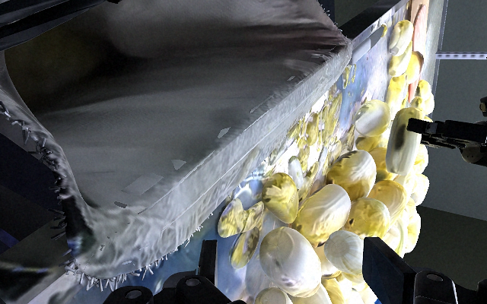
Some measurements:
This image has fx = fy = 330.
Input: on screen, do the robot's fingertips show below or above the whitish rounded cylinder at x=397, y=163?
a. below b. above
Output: a
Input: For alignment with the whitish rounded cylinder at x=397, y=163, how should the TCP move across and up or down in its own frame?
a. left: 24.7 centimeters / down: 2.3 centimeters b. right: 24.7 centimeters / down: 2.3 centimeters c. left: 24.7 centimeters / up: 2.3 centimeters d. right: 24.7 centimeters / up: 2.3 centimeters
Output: b
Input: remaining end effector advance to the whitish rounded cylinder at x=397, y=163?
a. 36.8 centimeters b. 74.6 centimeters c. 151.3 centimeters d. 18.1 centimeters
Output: a
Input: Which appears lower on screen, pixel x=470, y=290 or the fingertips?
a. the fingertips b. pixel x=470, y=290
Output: b
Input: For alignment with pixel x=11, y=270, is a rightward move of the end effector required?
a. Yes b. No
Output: b
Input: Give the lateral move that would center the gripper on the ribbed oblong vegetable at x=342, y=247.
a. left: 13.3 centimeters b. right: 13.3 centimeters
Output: b
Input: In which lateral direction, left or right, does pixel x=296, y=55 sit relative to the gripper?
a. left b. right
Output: b
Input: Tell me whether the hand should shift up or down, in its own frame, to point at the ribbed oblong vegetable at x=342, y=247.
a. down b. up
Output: a
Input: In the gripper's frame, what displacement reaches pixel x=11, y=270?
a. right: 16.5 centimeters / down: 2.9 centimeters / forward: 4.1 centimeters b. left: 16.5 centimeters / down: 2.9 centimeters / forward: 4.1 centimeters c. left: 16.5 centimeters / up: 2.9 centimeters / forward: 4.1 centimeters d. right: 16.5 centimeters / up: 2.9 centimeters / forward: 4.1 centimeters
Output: b
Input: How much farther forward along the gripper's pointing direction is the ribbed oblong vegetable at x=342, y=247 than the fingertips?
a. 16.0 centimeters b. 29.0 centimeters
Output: b
